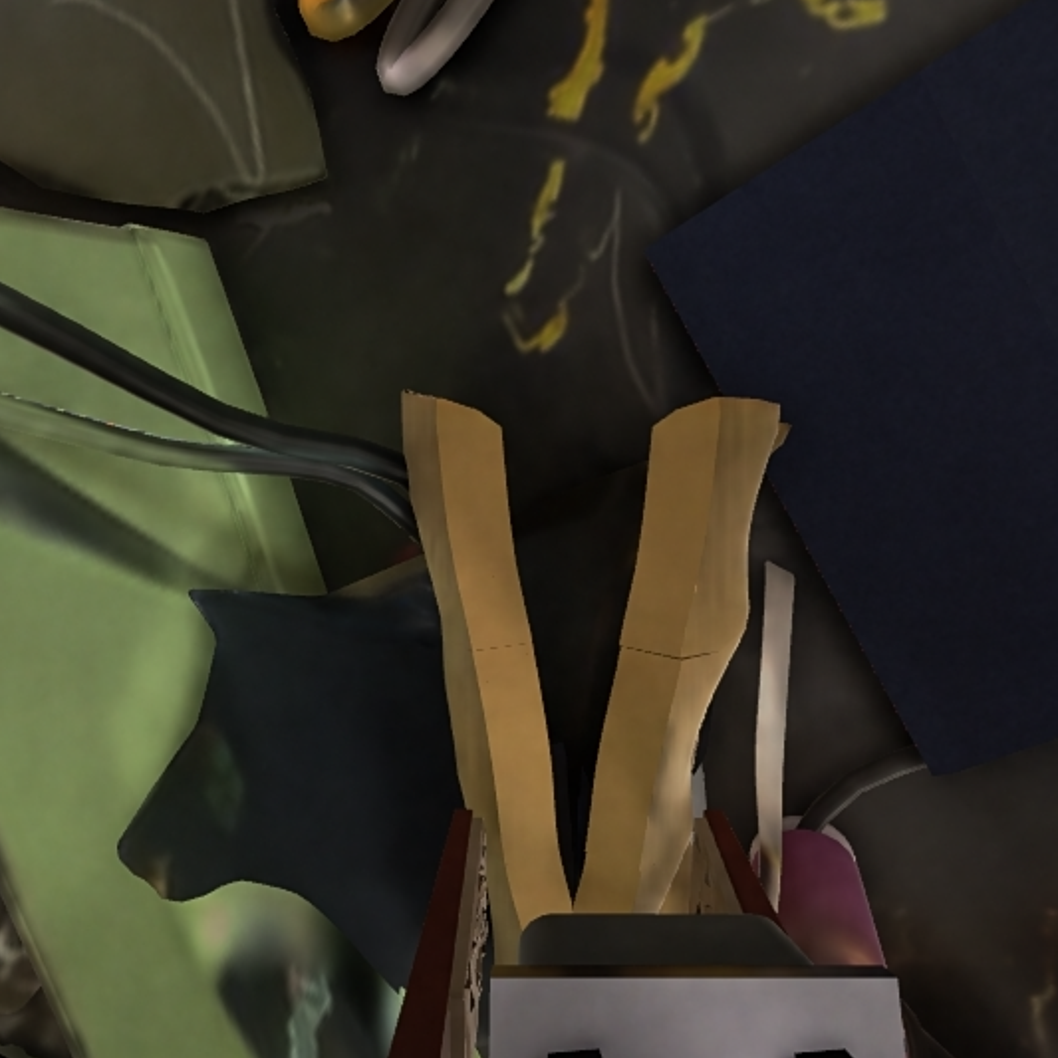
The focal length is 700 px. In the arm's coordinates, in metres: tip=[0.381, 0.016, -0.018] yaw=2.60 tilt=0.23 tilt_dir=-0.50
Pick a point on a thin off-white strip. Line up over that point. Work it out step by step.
Thin off-white strip: pixel (767, 779)
Spot straight below the gripper: (597, 819)
Error right in the image ~ 0.036 m
Error up in the image ~ 0.001 m
Image right, in the arm's axes = (cos(yaw), sin(yaw)) = (cos(2.60), sin(2.60)) = (-0.857, 0.516)
Image up, in the arm's axes = (-sin(yaw), cos(yaw)) = (-0.516, -0.857)
Move = error right * image right + error up * image up = 0.036 * (-0.857, 0.516) + 0.001 * (-0.516, -0.857) = (-0.031, 0.018) m
Goal = tip + move = (0.381, 0.016) + (-0.031, 0.018) = (0.350, 0.034) m
Length of the move = sqrt((-0.031)**2 + 0.018**2) = 0.036 m
Already lined up (within 0.02 m)? 0.036 >= 0.02, so no
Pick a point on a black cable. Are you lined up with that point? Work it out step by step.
Black cable: pixel (318, 463)
Spot straight below the gripper: (597, 819)
Error right in the image ~ -0.052 m
Error up in the image ~ 0.076 m
Image right, in the arm's axes = (cos(yaw), sin(yaw)) = (cos(2.60), sin(2.60)) = (-0.857, 0.516)
Image up, in the arm's axes = (-sin(yaw), cos(yaw)) = (-0.516, -0.857)
Move = error right * image right + error up * image up = -0.052 * (-0.857, 0.516) + 0.076 * (-0.516, -0.857) = (0.005, -0.092) m
Goal = tip + move = (0.381, 0.016) + (0.005, -0.092) = (0.386, -0.076) m
Length of the move = sqrt(0.005**2 + (-0.092)**2) = 0.092 m
Lined up (within 0.02 m)? 0.092 >= 0.02, so no
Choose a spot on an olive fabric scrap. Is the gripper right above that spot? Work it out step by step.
Olive fabric scrap: pixel (52, 98)
Spot straight below the gripper: (597, 819)
Error right in the image ~ -0.165 m
Error up in the image ~ 0.167 m
Image right, in the arm's axes = (cos(yaw), sin(yaw)) = (cos(2.60), sin(2.60)) = (-0.857, 0.516)
Image up, in the arm's axes = (-sin(yaw), cos(yaw)) = (-0.516, -0.857)
Move = error right * image right + error up * image up = -0.165 * (-0.857, 0.516) + 0.167 * (-0.516, -0.857) = (0.055, -0.228) m
Goal = tip + move = (0.381, 0.016) + (0.055, -0.228) = (0.436, -0.212) m
Length of the move = sqrt(0.055**2 + (-0.228)**2) = 0.235 m
Lined up (within 0.02 m)? 0.235 >= 0.02, so no
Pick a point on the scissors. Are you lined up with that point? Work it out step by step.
Scissors: pixel (409, 46)
Spot straight below the gripper: (597, 819)
Error right in the image ~ -0.060 m
Error up in the image ~ 0.173 m
Image right, in the arm's axes = (cos(yaw), sin(yaw)) = (cos(2.60), sin(2.60)) = (-0.857, 0.516)
Image up, in the arm's axes = (-sin(yaw), cos(yaw)) = (-0.516, -0.857)
Move = error right * image right + error up * image up = -0.060 * (-0.857, 0.516) + 0.173 * (-0.516, -0.857) = (-0.038, -0.179) m
Goal = tip + move = (0.381, 0.016) + (-0.038, -0.179) = (0.343, -0.163) m
Length of the move = sqrt((-0.038)**2 + (-0.179)**2) = 0.183 m
Lined up (within 0.02 m)? 0.183 >= 0.02, so no
